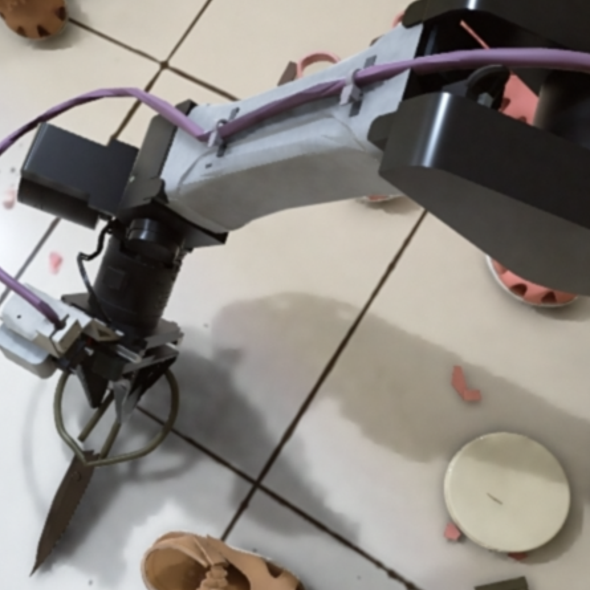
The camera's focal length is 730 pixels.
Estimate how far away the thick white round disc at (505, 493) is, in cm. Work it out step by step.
Actual size ~ 9.3 cm
Opposite edges: (465, 534), (548, 451)
Size in the image = sqrt((548 - 465)**2 + (534 - 451)**2) = 117 px
Distance from the camera = focal length * actual size / size in the image = 730 * 9.3 / 117 = 58.0 cm
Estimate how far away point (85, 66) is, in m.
0.753
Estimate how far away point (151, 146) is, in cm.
44.5
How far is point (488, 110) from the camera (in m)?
0.256
